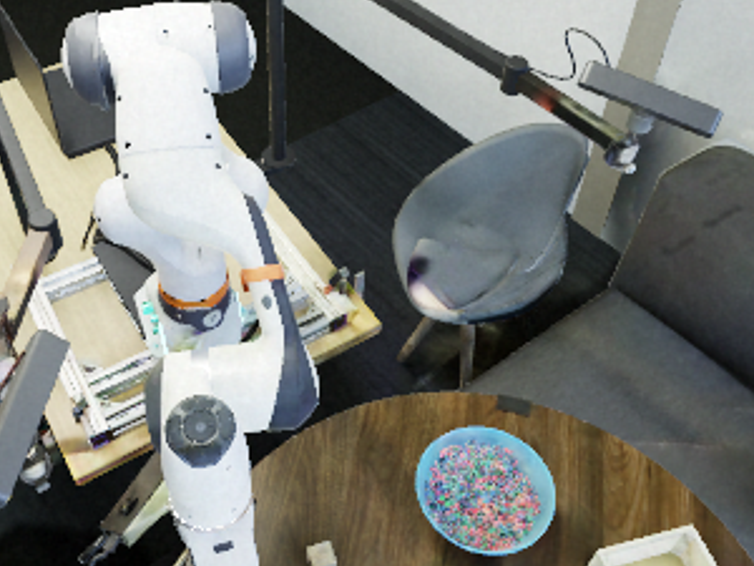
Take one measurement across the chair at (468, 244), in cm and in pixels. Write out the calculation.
Real span: about 43.8 cm
Endpoints: (394, 227), (562, 267)
Span in pixels = sqrt((562 - 394)^2 + (267 - 227)^2) = 173 px
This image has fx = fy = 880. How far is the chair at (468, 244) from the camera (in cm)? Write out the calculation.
Distance = focal length * real span / span in pixels = 880 * 43.8 / 173 = 222.8 cm
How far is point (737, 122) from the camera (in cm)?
233.7
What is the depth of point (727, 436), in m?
1.993
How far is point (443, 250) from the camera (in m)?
2.275
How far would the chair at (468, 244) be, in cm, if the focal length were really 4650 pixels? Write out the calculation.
Distance = focal length * real span / span in pixels = 4650 * 43.8 / 173 = 1177.3 cm
